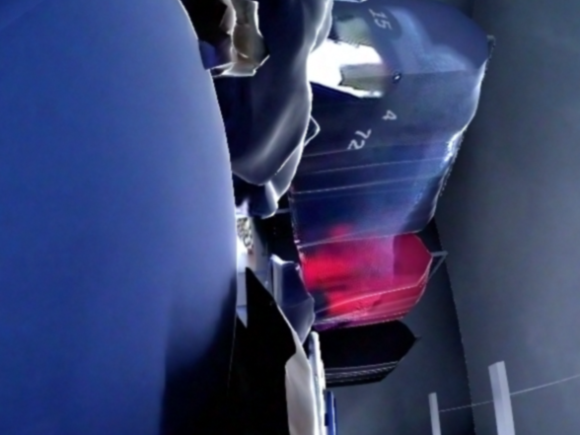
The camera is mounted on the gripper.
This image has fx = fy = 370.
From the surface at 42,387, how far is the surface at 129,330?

About 52 mm.

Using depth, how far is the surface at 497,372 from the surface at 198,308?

About 1919 mm.

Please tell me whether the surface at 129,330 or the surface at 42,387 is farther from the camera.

The surface at 129,330.

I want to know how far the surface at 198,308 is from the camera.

About 206 mm.

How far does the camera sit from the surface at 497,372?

About 1585 mm.

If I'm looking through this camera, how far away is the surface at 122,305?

About 127 mm.

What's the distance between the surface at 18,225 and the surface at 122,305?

About 59 mm.

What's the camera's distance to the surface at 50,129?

About 92 mm.

